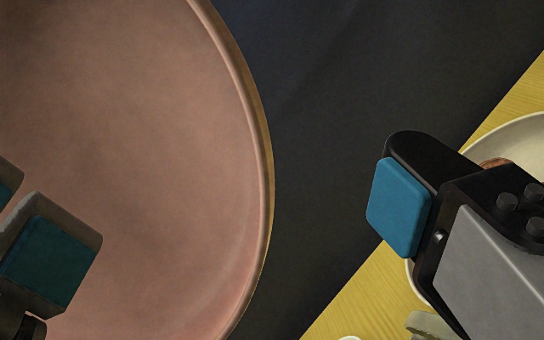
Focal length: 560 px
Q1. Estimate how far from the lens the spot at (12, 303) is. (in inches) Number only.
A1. 6.2

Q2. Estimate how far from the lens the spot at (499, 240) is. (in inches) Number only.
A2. 4.5

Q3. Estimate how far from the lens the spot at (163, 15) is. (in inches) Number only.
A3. 8.2

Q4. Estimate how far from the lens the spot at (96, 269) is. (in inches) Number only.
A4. 10.2

